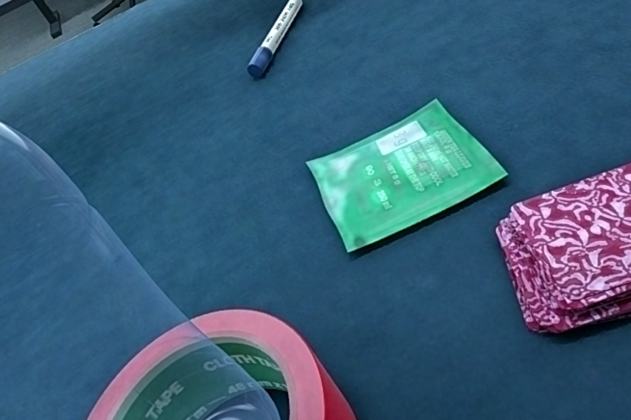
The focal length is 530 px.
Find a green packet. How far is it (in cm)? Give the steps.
Pixel: (399, 198)
Opposite edges: (327, 209), (474, 138)
Size in pixels = sqrt((474 - 327)^2 + (209 - 138)^2) = 163 px
Physical size: about 9.6 cm
Depth = focal length * physical size / size in pixels = 530 * 9.6 / 163 = 31.2 cm
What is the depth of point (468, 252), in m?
0.258
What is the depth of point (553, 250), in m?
0.224
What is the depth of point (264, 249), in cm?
30.9
